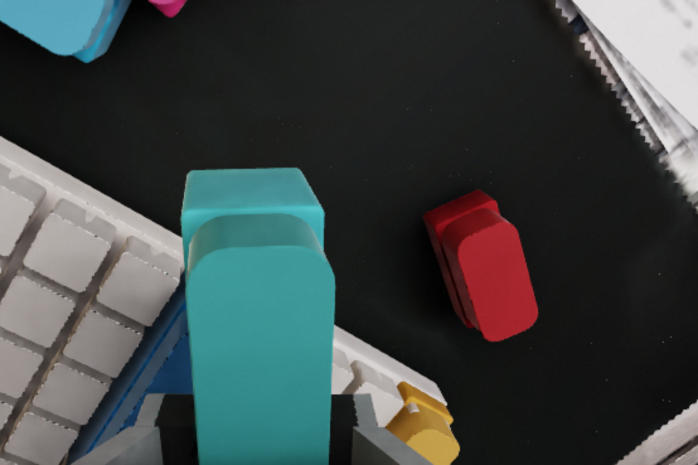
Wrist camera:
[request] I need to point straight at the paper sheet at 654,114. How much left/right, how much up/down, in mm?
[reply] Right: 184 millimetres, up: 59 millimetres.
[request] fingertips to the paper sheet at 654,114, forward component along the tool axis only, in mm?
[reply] 160 millimetres.
